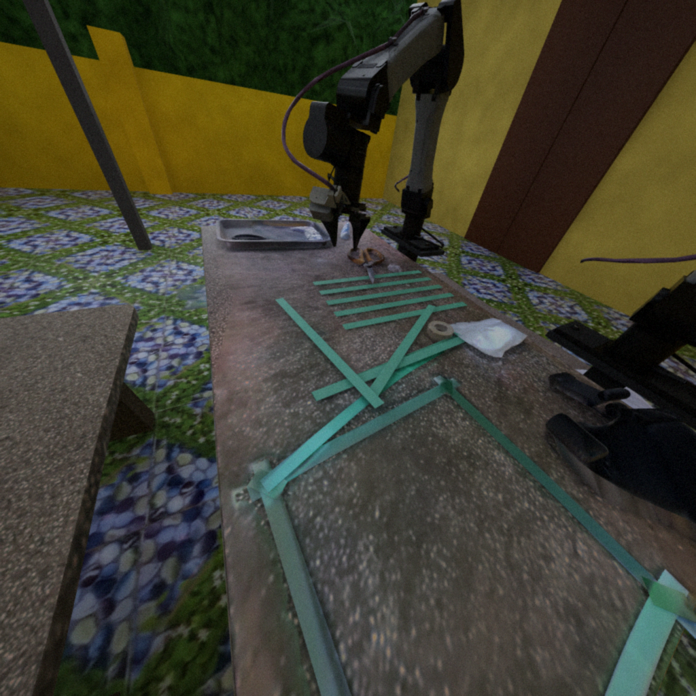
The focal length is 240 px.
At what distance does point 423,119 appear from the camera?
0.56 metres

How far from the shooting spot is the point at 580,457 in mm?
262

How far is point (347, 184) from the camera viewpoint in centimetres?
46.7

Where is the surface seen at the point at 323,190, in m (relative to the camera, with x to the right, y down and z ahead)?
(-0.044, -0.280, 0.428)

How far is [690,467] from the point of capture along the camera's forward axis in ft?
0.79

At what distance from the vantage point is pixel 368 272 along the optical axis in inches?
22.48

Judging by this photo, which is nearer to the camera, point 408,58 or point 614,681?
point 614,681

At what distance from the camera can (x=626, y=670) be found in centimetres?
16.4

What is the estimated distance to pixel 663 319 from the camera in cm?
34.0

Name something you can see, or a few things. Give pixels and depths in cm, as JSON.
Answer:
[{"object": "metal tray", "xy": [230, 228], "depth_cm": 71.5}, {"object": "long green strip", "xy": [299, 458], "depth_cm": 24.3}, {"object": "brown handled scissors", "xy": [355, 260], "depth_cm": 62.2}, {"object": "black strap", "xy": [659, 478], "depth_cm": 24.5}]

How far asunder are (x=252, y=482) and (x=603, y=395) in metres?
0.42

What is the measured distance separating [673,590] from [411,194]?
0.81m

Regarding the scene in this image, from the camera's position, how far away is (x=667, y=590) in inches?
7.78

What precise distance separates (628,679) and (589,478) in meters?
0.14

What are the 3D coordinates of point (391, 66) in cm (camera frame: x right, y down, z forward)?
(7.3, -47.1, 40.3)

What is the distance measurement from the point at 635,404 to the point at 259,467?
0.93 meters

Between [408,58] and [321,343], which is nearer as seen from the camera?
[321,343]

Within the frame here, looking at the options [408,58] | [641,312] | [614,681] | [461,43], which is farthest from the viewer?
[461,43]
